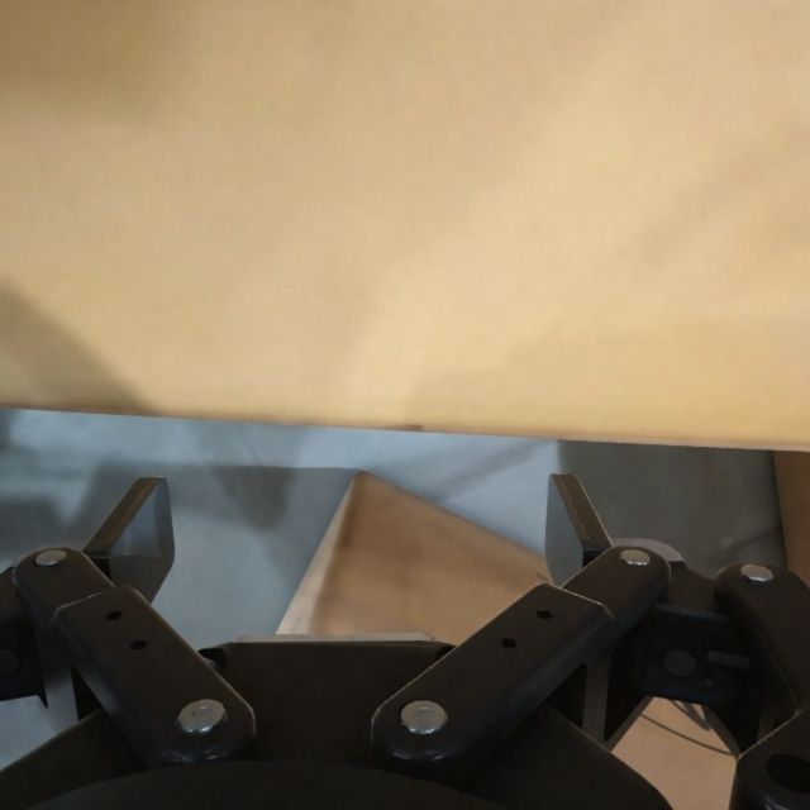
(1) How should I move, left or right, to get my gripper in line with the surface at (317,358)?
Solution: left
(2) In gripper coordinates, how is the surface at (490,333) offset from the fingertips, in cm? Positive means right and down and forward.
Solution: 3.5, -2.9, 4.5
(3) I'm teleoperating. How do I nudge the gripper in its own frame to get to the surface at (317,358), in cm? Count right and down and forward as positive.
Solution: -1.5, -2.2, 4.4
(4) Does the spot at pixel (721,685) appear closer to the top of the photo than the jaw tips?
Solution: no
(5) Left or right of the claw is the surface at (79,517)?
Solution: left
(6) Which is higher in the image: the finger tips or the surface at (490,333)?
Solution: the surface at (490,333)
